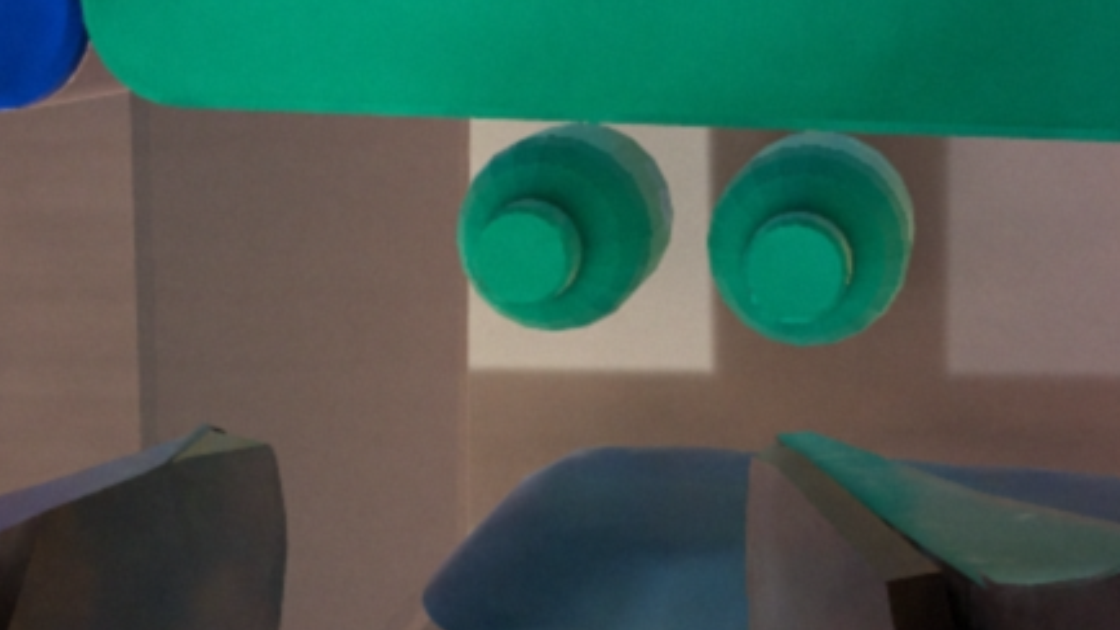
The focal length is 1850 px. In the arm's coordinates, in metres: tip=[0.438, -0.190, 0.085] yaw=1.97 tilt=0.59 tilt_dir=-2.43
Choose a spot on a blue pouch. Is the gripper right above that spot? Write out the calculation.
Blue pouch: pixel (584, 540)
Going straight down, the gripper lands at: (739, 175)
Error right in the picture ~ -0.011 m
Error up in the picture ~ -0.037 m
Picture right, in the arm's axes = (cos(yaw), sin(yaw)) = (cos(1.97), sin(1.97)) = (-0.389, 0.921)
Picture up, in the arm's axes = (-sin(yaw), cos(yaw)) = (-0.921, -0.389)
Move = error right * picture right + error up * picture up = -0.011 * (-0.389, 0.921) + (-0.037) * (-0.921, -0.389) = (0.038, 0.004) m
Target = tip + move = (0.438, -0.190) + (0.038, 0.004) = (0.476, -0.186) m
Length of the move = sqrt(0.038**2 + 0.004**2) = 0.038 m
Lined up (within 0.02 m)? 0.038 >= 0.02, so no
